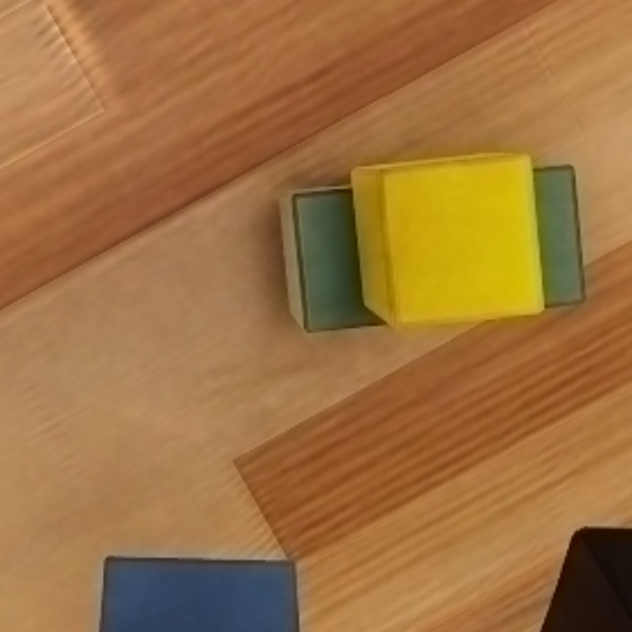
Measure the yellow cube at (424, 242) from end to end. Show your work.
True size: about 3.6 cm
Edge pixels: (358, 249), (537, 231)
Size in pixels = sqrt((537 - 358)^2 + (249 - 231)^2) = 180 px
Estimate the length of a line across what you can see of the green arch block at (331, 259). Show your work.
True size: about 3.1 cm
Edge pixels: (324, 187), (339, 330)
Size in pixels = sqrt((339 - 324)^2 + (330 - 187)^2) = 144 px
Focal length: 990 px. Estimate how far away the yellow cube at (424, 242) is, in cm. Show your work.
Distance from the camera = focal length * true size / size in pixels = 990 * 3.6 / 180 = 19.8 cm
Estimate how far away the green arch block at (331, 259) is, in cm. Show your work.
Distance from the camera = focal length * true size / size in pixels = 990 * 3.1 / 144 = 21.3 cm
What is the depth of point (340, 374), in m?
0.243
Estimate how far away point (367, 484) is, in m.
0.244
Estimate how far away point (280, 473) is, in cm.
24.4
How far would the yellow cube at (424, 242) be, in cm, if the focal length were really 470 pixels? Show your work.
Distance from the camera = focal length * true size / size in pixels = 470 * 3.6 / 180 = 9.4 cm
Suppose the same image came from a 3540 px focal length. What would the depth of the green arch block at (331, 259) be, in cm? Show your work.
Distance from the camera = focal length * true size / size in pixels = 3540 * 3.1 / 144 = 76.2 cm
